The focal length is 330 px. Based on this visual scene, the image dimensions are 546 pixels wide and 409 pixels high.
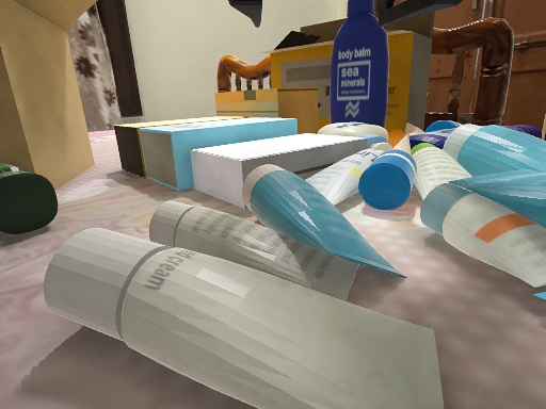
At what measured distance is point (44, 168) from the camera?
0.34 metres

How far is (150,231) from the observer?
0.17m

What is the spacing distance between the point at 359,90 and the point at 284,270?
0.42 metres

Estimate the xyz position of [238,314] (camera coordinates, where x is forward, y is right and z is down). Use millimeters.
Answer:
(95, -10, 32)

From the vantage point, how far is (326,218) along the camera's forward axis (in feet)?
0.54

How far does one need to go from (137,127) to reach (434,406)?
0.38 m

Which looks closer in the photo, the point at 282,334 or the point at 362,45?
the point at 282,334

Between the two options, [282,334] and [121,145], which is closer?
[282,334]

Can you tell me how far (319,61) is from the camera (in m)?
0.64

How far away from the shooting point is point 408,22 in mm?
631

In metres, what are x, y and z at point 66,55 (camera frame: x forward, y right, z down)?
(0.439, -0.276, -0.199)

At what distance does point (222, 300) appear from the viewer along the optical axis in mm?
98

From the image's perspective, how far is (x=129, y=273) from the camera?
0.351 feet

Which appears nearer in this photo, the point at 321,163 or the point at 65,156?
the point at 321,163

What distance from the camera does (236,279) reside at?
0.11 meters

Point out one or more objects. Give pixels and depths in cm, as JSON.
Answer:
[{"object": "white box", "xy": [242, 151], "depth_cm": 29.5}, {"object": "teal blue tube", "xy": [294, 198], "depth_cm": 17.5}]

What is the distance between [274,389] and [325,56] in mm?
647

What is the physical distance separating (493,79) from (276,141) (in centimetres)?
52.6
